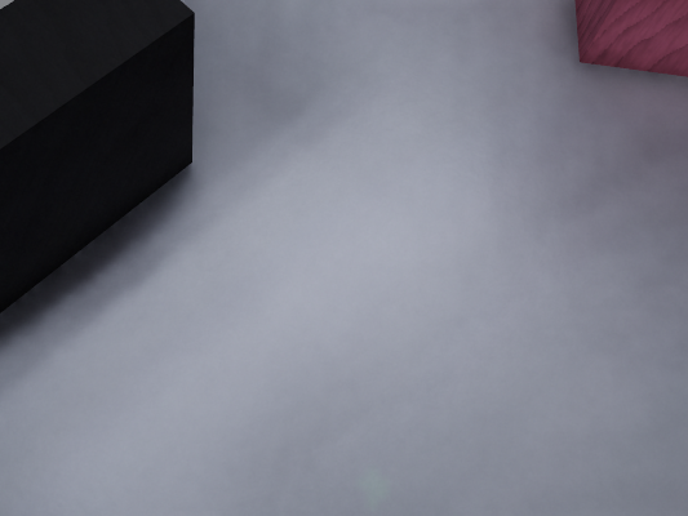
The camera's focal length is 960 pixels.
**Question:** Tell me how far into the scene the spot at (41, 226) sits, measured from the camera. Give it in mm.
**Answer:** 171 millimeters.

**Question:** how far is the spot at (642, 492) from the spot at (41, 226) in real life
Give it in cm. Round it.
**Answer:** 12 centimeters.

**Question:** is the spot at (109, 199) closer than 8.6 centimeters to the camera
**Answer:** No.

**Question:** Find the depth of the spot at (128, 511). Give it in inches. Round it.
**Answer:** 7 inches.

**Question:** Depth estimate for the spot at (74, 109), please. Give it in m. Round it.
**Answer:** 0.15 meters.

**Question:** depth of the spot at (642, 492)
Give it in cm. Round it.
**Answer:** 19 centimeters.

